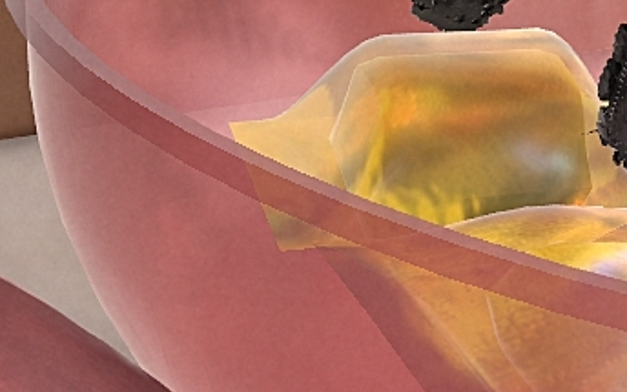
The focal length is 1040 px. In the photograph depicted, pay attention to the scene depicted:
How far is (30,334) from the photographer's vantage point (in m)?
0.141

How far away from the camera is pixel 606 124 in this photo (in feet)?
0.561

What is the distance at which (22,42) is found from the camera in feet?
0.844

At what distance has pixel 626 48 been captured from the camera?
0.546 ft
